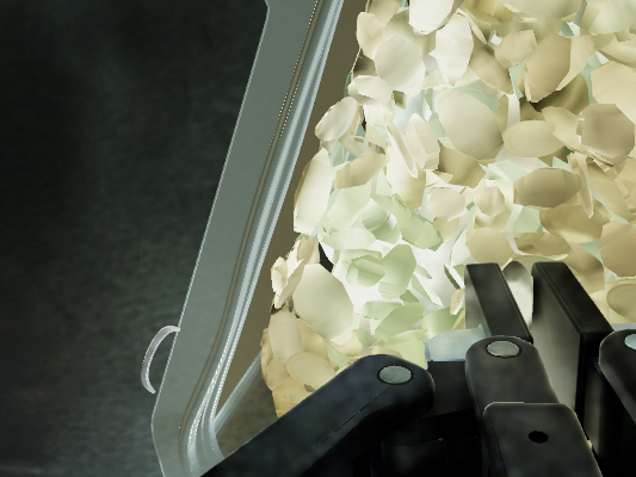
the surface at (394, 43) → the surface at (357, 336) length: 0.079 m
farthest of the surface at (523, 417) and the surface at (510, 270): the surface at (510, 270)
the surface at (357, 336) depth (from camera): 0.208 m
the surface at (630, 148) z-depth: 0.175 m
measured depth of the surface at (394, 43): 0.177 m
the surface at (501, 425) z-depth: 0.096 m
